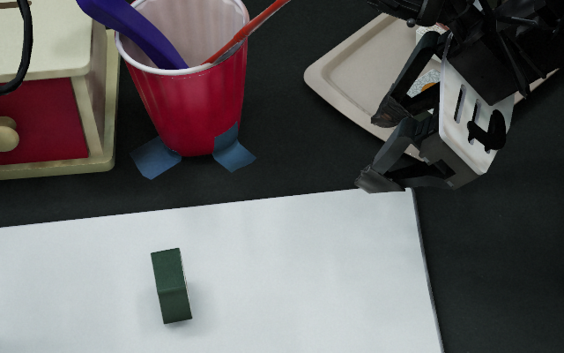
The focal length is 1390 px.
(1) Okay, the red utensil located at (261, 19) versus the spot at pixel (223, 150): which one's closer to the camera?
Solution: The red utensil located at (261, 19)
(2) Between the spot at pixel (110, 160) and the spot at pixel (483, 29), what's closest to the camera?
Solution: The spot at pixel (483, 29)
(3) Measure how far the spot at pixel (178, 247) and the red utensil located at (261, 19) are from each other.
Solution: 188 mm
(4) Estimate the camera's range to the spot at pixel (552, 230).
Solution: 998 mm
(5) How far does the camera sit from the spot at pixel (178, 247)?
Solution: 1002 mm
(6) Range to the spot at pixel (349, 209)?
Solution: 1015 mm
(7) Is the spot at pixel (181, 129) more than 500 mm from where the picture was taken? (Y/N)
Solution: Y
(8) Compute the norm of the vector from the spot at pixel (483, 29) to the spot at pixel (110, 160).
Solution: 326 mm
